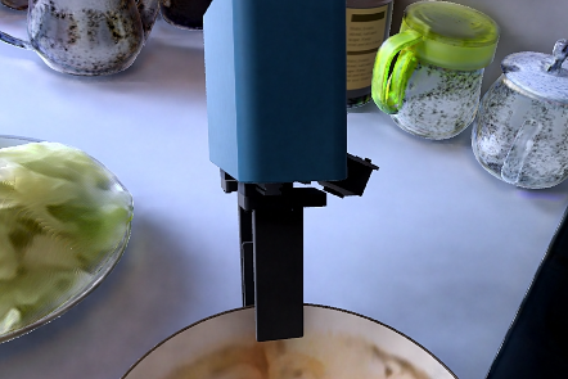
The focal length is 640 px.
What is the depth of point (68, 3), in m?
0.530
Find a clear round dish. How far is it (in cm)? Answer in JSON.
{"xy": [94, 283], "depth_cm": 34.6}
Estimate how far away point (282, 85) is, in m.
0.254
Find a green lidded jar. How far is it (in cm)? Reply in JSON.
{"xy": [442, 58], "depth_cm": 52.1}
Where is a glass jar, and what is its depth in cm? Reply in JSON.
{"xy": [515, 136], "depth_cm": 50.9}
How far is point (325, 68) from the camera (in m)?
0.258
